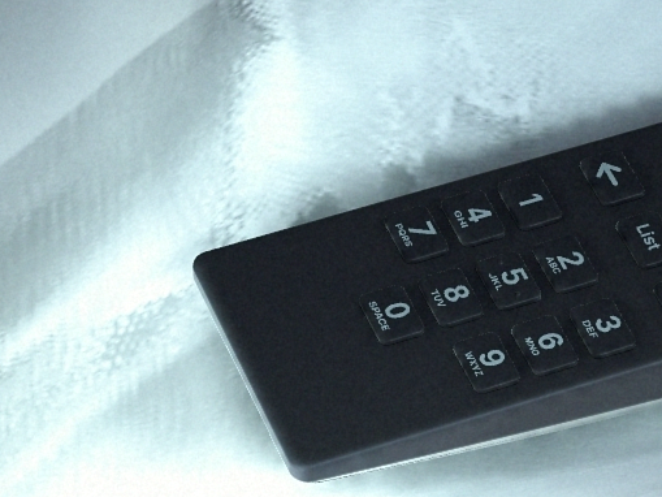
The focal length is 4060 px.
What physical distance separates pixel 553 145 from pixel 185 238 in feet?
0.20

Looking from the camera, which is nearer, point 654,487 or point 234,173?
point 654,487

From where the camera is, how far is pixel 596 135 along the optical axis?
2.085 ft

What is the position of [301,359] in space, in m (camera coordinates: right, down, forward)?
(-0.004, 0.016, 0.583)

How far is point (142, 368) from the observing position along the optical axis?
622 mm

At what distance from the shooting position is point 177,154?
0.64 m

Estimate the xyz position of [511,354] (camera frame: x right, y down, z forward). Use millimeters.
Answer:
(26, 15, 584)

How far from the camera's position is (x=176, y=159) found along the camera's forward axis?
0.64 meters

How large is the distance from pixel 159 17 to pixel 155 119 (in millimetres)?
19

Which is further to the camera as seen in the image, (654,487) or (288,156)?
(288,156)

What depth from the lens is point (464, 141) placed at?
24.91 inches

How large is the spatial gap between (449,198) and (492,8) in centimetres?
5.5

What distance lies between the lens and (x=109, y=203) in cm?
64.4

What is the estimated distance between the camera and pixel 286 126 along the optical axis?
0.63m

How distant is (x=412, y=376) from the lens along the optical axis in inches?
22.87

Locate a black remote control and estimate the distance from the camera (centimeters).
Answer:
(394, 308), 58.8 centimeters
